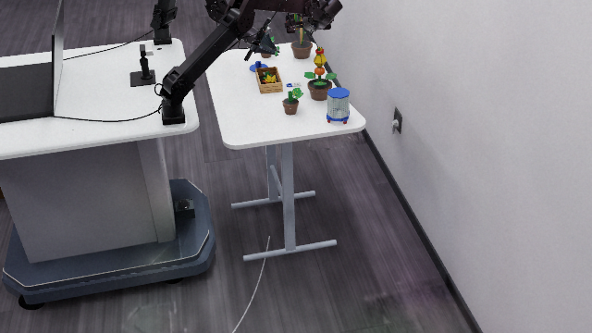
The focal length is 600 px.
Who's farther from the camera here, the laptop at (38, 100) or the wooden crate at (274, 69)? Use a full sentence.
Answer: Seen from the camera, of the laptop at (38, 100) and the wooden crate at (274, 69) the further one is the wooden crate.
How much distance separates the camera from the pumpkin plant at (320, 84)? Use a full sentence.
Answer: From the look of it, the pumpkin plant at (320, 84) is 2.00 meters from the camera.
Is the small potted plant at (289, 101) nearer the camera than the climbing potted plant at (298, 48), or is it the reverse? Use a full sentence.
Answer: Weighing the small potted plant at (289, 101) against the climbing potted plant at (298, 48) for camera distance, the nearer is the small potted plant.
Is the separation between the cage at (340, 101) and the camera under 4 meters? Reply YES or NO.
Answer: YES
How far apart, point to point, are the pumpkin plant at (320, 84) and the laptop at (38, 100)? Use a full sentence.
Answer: In the real scene, the pumpkin plant at (320, 84) and the laptop at (38, 100) are separated by 0.90 meters, point to point.
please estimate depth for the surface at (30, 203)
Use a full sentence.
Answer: Seen from the camera, the surface at (30, 203) lies at a depth of 2.06 meters.
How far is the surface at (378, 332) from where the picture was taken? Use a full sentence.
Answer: The camera is separated from the surface at (378, 332) by 2.07 meters.
